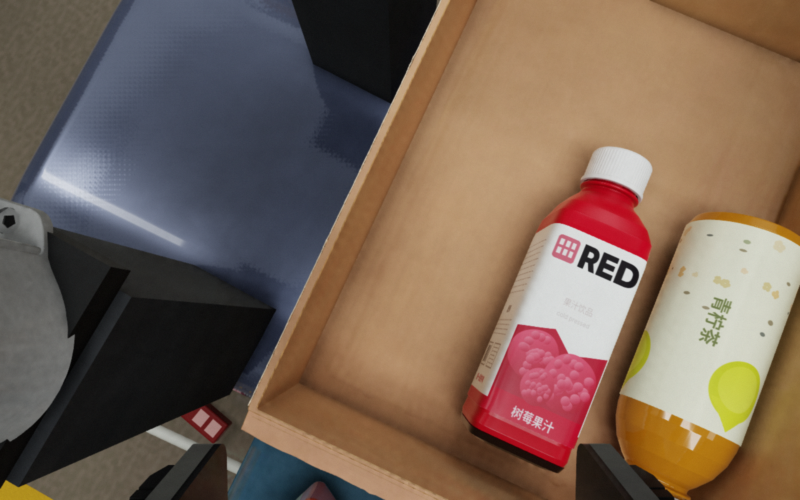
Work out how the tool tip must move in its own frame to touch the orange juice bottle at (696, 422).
Shift 157 millimetres right, 48 millimetres down and 151 millimetres forward.

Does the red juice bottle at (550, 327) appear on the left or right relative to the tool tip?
Right for the red juice bottle at (550, 327).

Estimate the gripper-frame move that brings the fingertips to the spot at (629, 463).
The TCP reaches the spot at (629, 463) after a tool-frame translation of 133 millimetres right, 82 millimetres down and 174 millimetres forward.

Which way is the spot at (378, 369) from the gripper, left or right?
It's left for the spot at (378, 369).

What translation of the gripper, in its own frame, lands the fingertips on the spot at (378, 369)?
Using the gripper's own axes, the move from the fingertips to the spot at (378, 369) is 15 millimetres left, 40 millimetres down and 221 millimetres forward.

